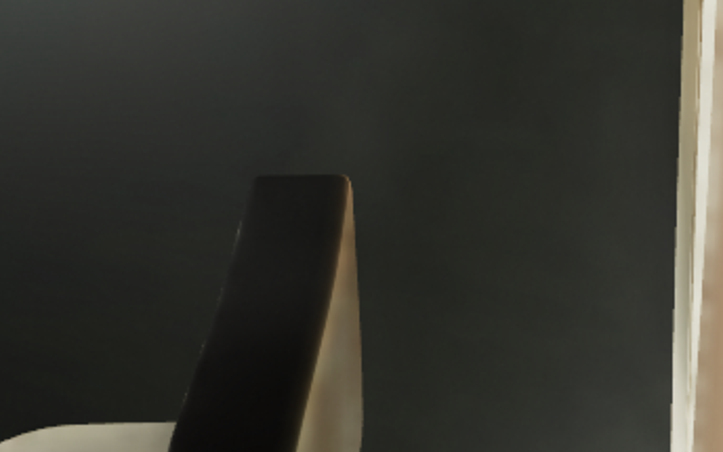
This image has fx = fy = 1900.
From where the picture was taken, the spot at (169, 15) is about 0.366 metres away.
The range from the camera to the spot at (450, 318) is 0.380 metres.
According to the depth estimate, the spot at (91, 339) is 0.402 metres from the camera.
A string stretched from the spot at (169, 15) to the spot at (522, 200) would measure 0.076 metres.
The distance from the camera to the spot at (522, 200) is 0.365 metres.
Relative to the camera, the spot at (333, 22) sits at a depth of 0.358 metres.
